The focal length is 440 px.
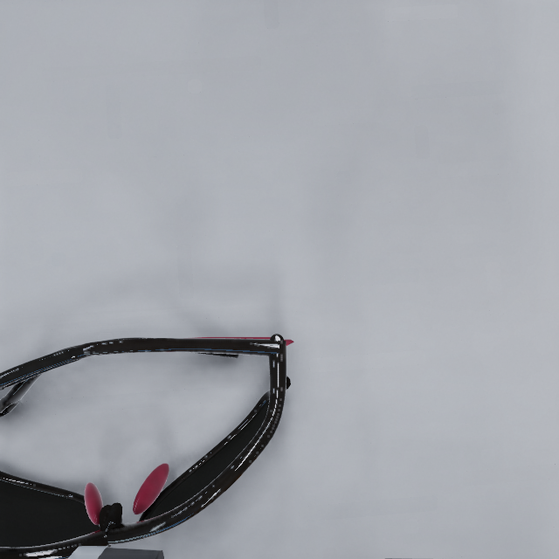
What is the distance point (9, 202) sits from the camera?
0.168 m

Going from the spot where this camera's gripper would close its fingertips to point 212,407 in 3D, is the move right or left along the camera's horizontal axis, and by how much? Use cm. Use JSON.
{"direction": "left", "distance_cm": 2.4}

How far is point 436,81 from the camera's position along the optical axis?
0.570 feet

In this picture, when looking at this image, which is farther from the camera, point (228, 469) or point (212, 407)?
point (212, 407)

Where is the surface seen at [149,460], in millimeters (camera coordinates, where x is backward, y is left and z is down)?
(-166, 49, 69)

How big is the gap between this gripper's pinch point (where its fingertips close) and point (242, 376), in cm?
9.1

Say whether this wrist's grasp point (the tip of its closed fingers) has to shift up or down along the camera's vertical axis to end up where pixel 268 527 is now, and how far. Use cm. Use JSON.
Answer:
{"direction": "down", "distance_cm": 3.7}

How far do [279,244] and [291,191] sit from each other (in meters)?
0.021

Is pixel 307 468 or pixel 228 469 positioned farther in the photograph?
pixel 307 468

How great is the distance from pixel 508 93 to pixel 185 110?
0.129 metres

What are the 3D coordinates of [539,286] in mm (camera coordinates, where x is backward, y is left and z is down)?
(-172, -102, 3)

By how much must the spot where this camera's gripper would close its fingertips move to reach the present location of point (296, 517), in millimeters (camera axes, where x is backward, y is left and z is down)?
(-86, -8, 34)

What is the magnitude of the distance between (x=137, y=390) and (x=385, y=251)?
0.110m

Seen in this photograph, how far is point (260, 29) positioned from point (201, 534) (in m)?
0.197

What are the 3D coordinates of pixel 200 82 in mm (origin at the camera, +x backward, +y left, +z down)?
(-171, 31, -77)

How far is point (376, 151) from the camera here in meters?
0.172

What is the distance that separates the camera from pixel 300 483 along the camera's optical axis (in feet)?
0.546

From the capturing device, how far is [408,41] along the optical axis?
17.4 centimetres

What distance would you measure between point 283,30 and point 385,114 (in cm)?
5.3

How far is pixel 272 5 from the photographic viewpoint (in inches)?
6.82

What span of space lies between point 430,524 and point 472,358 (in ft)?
0.215

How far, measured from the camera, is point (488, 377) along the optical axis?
6.68 inches

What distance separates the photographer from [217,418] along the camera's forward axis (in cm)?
16.7

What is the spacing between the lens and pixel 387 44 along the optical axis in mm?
174
